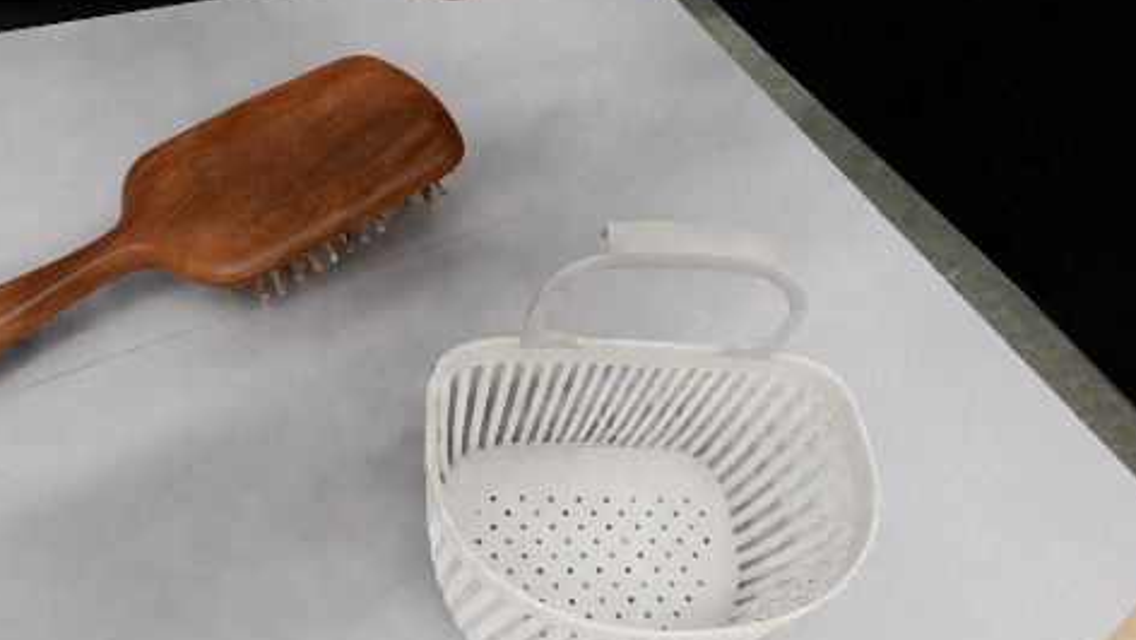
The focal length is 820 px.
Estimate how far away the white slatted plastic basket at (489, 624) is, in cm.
26.4
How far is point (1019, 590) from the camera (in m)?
0.351
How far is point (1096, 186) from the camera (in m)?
1.238
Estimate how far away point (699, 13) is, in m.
1.646
